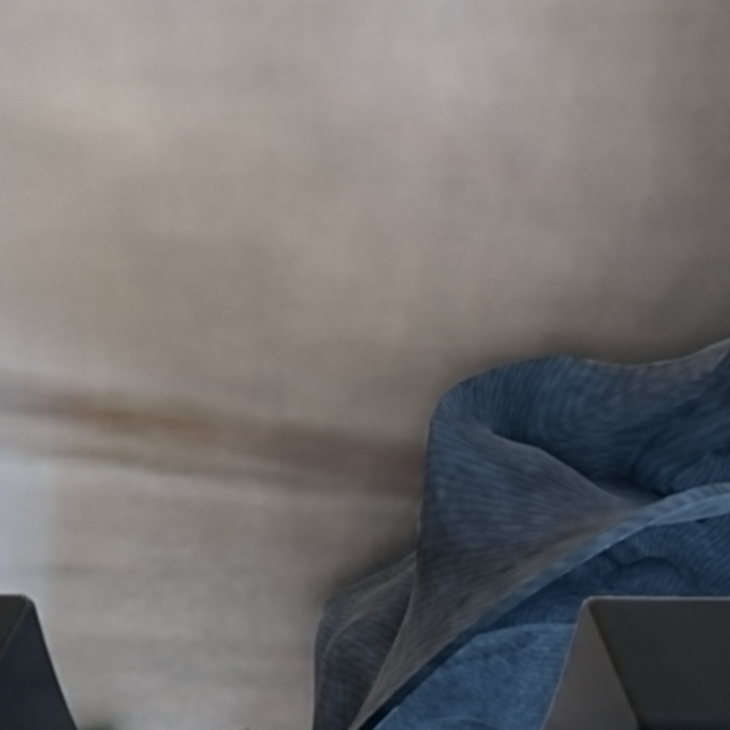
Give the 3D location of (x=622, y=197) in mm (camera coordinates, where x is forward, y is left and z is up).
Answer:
(130, -37, 24)

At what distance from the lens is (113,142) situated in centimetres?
10.9

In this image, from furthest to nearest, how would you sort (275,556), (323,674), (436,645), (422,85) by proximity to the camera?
(275,556) → (323,674) → (422,85) → (436,645)

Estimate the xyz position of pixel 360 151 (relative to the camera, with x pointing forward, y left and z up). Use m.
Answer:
(0.117, 0.001, 0.027)

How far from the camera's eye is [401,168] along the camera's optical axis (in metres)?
0.120

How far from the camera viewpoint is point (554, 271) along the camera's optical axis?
0.136 meters

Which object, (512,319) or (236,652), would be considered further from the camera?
(236,652)

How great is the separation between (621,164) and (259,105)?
51 millimetres

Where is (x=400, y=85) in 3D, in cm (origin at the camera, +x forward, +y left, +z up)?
(11.2, -0.4, 3.5)

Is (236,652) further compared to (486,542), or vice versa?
(236,652)

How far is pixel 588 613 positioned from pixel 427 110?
8.0 cm

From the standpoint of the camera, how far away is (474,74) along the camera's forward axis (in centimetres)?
11.4

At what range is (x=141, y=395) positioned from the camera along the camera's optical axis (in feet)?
0.437

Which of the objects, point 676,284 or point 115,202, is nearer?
point 115,202

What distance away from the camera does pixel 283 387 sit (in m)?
0.138

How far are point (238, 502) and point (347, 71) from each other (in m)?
0.074

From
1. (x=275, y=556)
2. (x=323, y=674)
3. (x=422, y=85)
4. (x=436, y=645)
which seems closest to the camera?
(x=436, y=645)

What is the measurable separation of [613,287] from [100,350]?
0.077 meters

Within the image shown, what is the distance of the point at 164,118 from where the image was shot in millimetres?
109

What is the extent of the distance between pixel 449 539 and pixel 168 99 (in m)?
0.061

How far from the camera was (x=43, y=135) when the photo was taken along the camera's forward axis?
10.7cm

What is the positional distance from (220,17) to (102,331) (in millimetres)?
46

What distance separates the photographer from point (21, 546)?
14.7 cm
